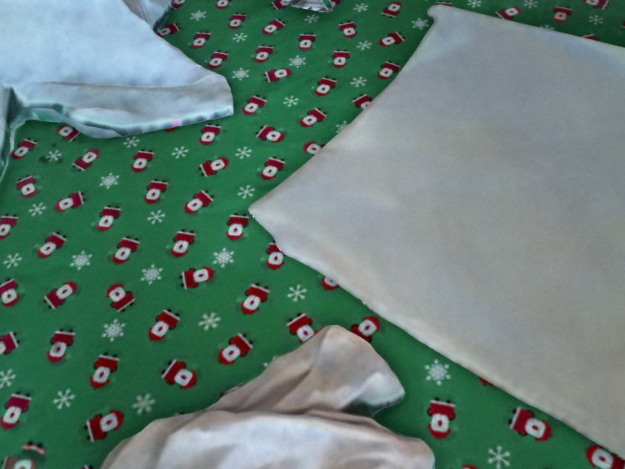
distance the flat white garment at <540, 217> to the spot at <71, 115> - 35.1 cm.
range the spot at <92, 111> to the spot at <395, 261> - 26.0 cm.
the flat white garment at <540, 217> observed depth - 39.8 cm.
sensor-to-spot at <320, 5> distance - 53.0 cm.
